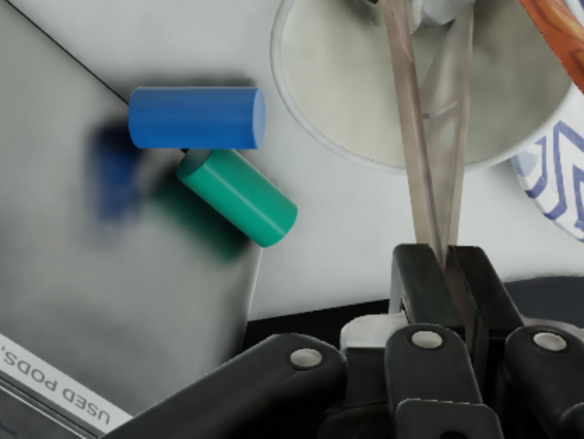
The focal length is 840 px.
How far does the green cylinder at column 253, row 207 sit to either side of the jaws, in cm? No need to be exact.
Left by 5 centimeters.

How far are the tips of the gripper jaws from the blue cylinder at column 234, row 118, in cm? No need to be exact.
22 centimeters.

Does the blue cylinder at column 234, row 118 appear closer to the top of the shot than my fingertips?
Yes.

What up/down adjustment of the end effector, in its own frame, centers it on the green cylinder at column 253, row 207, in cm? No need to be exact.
Down by 7 centimeters.

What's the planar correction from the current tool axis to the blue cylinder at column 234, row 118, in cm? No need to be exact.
Left by 5 centimeters, then down by 2 centimeters.

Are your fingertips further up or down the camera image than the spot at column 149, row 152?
Down.

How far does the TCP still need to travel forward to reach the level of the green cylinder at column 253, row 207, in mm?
240 millimeters.

